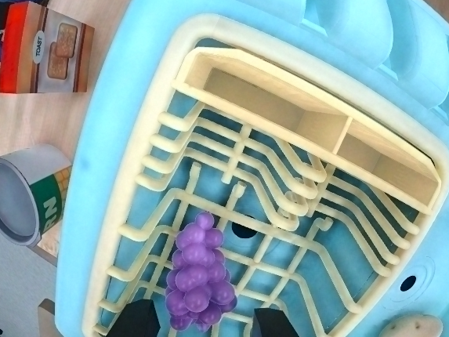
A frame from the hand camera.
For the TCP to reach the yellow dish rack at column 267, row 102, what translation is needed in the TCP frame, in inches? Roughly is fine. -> right 1 inch, then up 4 inches, then forward 1 inch
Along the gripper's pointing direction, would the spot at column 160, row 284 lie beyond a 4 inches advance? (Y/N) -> N
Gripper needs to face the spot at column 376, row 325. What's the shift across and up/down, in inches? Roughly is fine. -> right 6 inches, then down 4 inches
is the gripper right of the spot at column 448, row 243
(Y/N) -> N
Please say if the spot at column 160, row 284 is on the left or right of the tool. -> left
